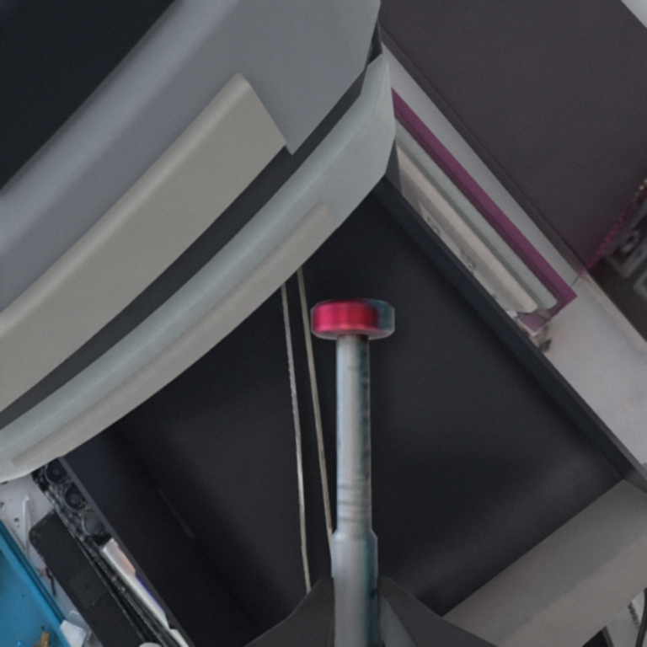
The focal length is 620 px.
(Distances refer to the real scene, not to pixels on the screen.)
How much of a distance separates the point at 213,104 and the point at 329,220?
59 millimetres

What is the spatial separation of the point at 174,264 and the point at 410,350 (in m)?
0.103

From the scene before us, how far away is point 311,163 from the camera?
106 millimetres

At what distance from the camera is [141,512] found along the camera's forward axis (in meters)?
0.179

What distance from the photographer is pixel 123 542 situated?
0.528 ft

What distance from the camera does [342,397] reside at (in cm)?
14.2

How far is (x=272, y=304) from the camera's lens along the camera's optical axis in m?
0.192

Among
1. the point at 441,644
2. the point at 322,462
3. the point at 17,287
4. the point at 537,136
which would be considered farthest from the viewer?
the point at 537,136

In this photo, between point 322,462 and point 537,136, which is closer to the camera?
point 322,462

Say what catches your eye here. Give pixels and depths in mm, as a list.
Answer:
- metal tweezers [310,352]: 181 mm
- red-capped screwdriver [353,344]: 143 mm

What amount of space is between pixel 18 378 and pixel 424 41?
10.10 inches

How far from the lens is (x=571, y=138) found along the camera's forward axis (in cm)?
26.8

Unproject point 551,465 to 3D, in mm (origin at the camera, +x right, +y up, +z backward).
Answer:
(65, -41, -177)

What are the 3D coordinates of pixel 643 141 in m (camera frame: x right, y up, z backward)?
(0.136, 0.078, -0.263)

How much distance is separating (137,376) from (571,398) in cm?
10.1

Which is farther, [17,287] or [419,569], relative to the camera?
[419,569]

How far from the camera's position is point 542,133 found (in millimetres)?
270

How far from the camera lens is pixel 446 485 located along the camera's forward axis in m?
0.181
